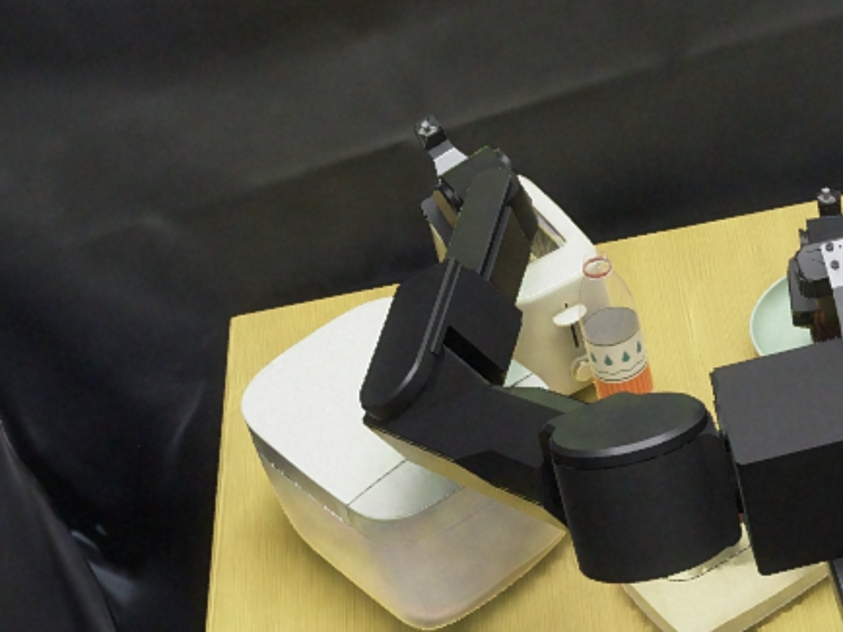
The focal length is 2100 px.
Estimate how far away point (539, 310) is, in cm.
225.1
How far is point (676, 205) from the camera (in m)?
2.634
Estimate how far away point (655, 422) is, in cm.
154.1
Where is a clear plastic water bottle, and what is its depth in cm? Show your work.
Location: (612, 354)
Edge pixels: (581, 330), (639, 317)
Size in pixels = sqrt((639 - 581)^2 + (330 - 317)^2) = 59 px
True size: about 6.2 cm
Depth = focal length * true size / size in pixels = 2100 * 6.2 / 59 = 220.7 cm
